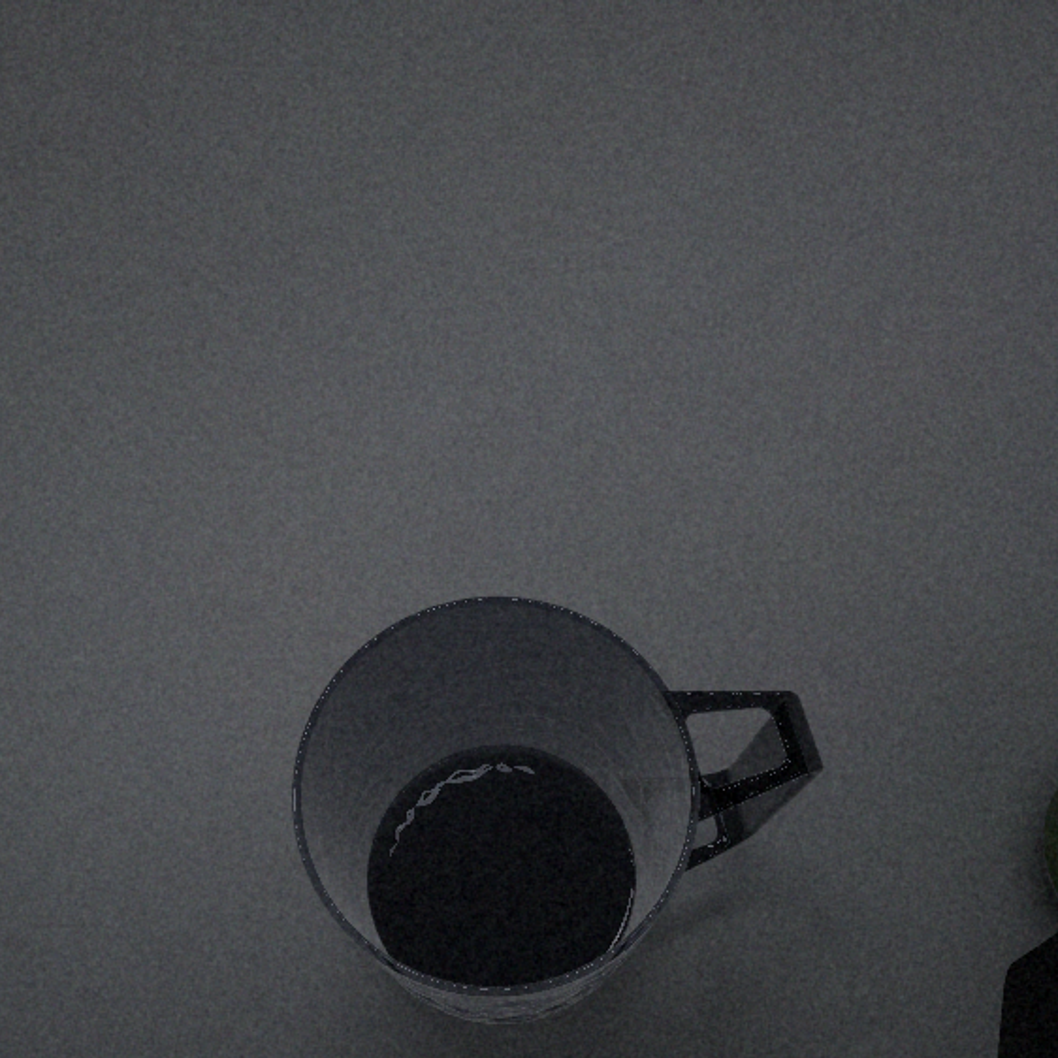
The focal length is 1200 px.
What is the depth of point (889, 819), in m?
0.323
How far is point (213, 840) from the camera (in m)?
0.321
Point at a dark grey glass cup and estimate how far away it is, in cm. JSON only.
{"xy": [462, 810], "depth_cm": 31.9}
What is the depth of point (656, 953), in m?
0.310
